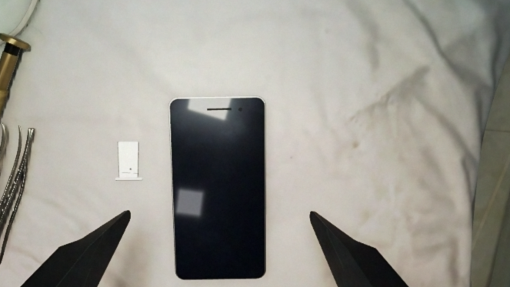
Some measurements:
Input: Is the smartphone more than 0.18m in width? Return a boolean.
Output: false
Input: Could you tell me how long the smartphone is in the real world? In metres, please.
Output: 0.152m
